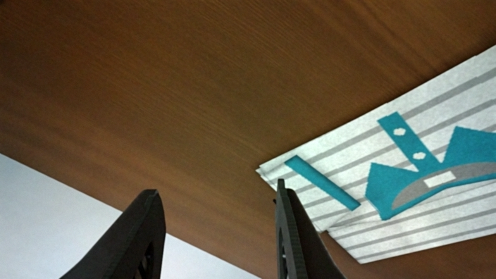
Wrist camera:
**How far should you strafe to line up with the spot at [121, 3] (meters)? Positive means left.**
0.097

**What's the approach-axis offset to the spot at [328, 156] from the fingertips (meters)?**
0.189

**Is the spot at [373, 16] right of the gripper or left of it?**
right

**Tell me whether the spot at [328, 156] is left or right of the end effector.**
right

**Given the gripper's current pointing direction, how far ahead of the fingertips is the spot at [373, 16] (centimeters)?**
18.8

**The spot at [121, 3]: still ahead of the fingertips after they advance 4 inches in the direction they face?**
Yes

